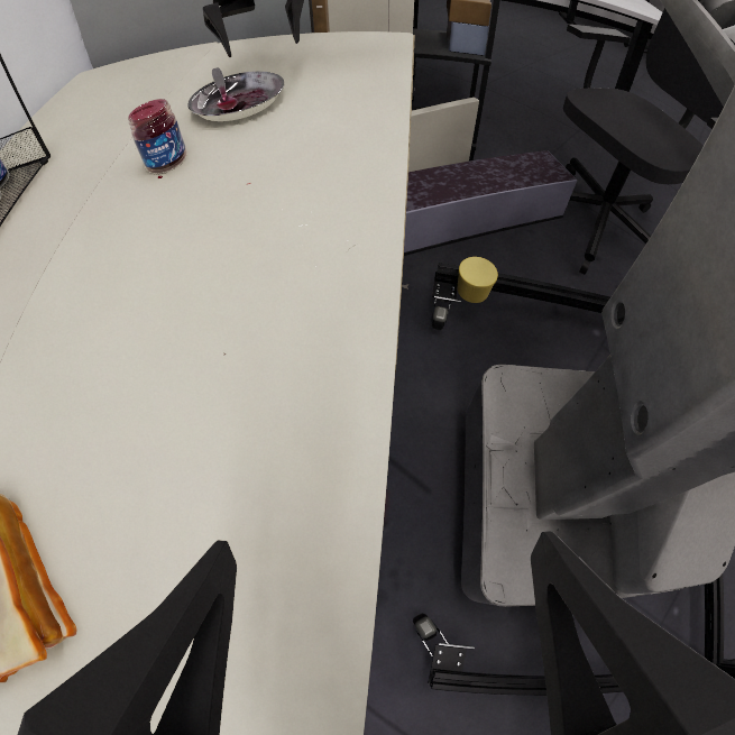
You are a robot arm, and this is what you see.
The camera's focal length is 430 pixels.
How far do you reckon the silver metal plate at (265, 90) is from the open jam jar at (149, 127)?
Approximately 23.0 centimetres.
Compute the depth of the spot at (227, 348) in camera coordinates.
Estimated at 34.0 centimetres.
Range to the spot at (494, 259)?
It's 137.9 centimetres away.
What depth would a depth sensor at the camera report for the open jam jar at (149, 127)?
The depth is 40.0 centimetres.
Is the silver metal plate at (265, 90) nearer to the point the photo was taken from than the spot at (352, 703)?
no
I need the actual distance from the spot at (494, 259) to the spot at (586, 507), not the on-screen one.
That's roughly 98.2 centimetres.
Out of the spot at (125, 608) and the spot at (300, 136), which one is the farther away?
The more distant is the spot at (300, 136).
